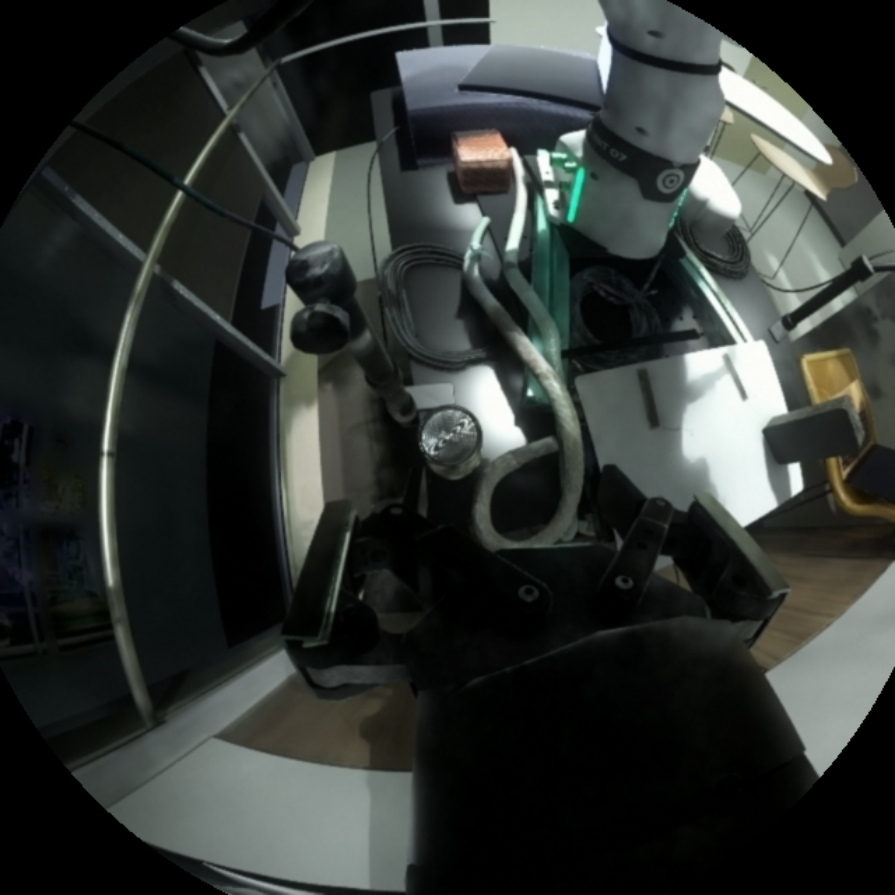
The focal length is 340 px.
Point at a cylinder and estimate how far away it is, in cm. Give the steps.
Location: (448, 439)
Edge pixels: (416, 441), (482, 441)
Span in the image = 482 − 416 = 66 px
Real span ≈ 5.5 cm
Distance from the camera = focal length × real span / span in the image = 340 × 5.5 / 66 = 28.3 cm
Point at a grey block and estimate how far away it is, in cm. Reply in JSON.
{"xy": [810, 425], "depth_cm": 20.5}
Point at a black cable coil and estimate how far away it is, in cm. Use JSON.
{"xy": [428, 251], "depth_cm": 39.3}
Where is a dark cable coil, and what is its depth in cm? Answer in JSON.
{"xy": [583, 283], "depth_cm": 34.9}
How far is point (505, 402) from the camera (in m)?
0.362
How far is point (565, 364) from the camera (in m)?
0.313
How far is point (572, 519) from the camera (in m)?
0.312
